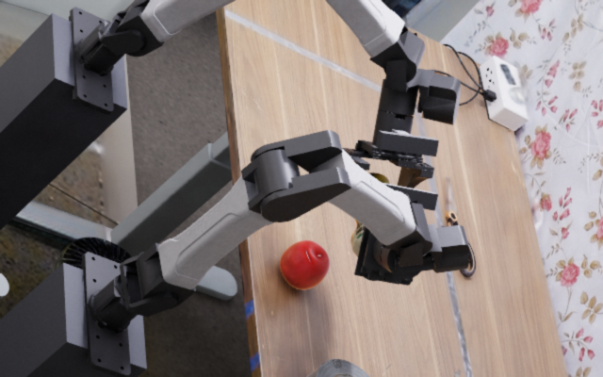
Distance from the surface at <122, 308> to the surface at <55, 79> (centimeters)? Answer in JSON.
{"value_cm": 46}
how far apart the white power strip box at <504, 108> and the surface at <57, 336>
Give it in centimeters. Answer in JSON.
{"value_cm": 135}
Need depth of the surface at <254, 329> from the camera. Give it in centimeters. Answer in JSON.
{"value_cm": 314}
What's the z-distance of the surface at <57, 336> from the camera (centimeters)? Answer in JSON.
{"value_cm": 287}
